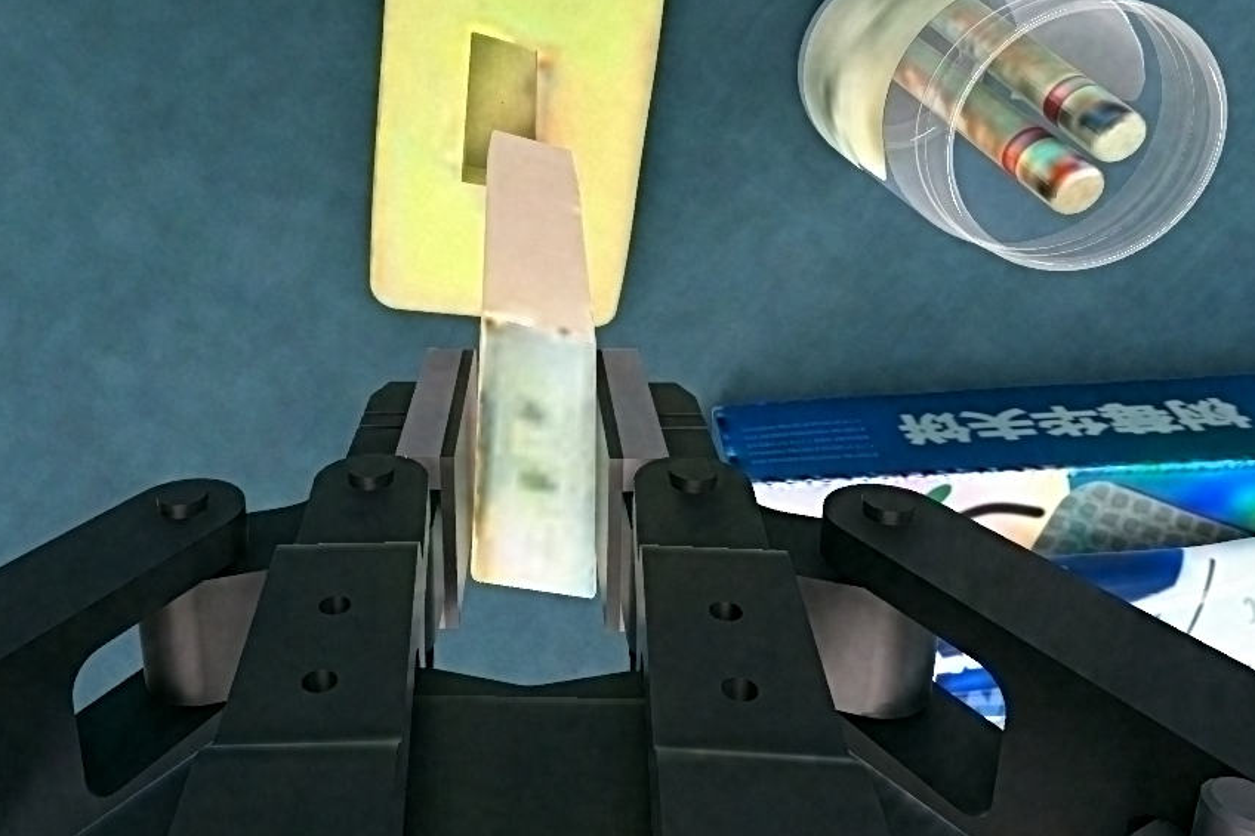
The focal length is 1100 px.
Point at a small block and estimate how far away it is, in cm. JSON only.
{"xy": [527, 327], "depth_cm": 13.5}
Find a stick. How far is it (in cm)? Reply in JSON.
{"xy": [1078, 105], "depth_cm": 23.1}
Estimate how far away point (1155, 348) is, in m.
0.338
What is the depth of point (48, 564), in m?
0.099
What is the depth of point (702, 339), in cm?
34.2
